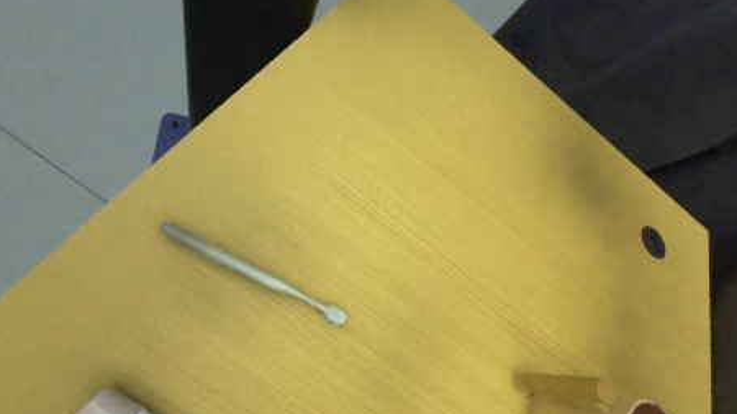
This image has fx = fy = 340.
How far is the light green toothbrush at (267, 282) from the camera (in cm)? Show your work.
Physical size ≈ 18.3 cm
Endpoints: (160, 227), (343, 321)
Apparent size = √((343 - 160)² + (321 - 227)²) = 206 px
Distance = focal length · physical size / apparent size = 340 · 18.3 / 206 = 30.2 cm
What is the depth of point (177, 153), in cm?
32.4
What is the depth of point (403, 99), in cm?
46.1
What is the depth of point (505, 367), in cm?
38.6
